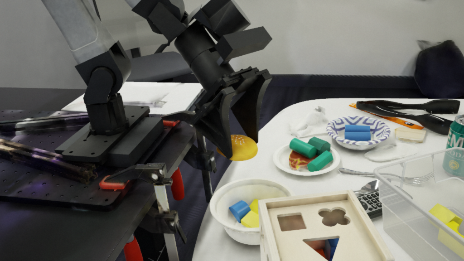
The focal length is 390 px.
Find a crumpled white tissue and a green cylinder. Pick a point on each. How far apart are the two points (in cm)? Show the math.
Crumpled white tissue: pixel (320, 122), depth ≈ 108.2 cm
Green cylinder: pixel (298, 144), depth ≈ 91.7 cm
Offset across the image ≈ 10.4 cm
Depth offset = 108.2 - 91.7 = 16.5 cm
Total distance = √(offset across the image² + depth offset²) = √(10.4² + 16.5²) = 19.5 cm
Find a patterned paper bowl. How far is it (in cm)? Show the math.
Location: (380, 132)
Edge pixels: (327, 132), (390, 132)
Size in pixels = 390 - 327 = 63 px
True size ≈ 14.4 cm
Depth = focal length · true size / size in pixels = 390 · 14.4 / 63 = 89.1 cm
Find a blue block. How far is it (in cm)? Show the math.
Location: (244, 210)
Edge pixels: (233, 215), (248, 205)
Size in pixels = √((248 - 233)² + (215 - 205)²) = 18 px
True size ≈ 3.4 cm
Depth = focal length · true size / size in pixels = 390 · 3.4 / 18 = 73.7 cm
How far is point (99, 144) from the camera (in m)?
0.66
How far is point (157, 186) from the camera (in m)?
0.60
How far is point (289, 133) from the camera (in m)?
1.05
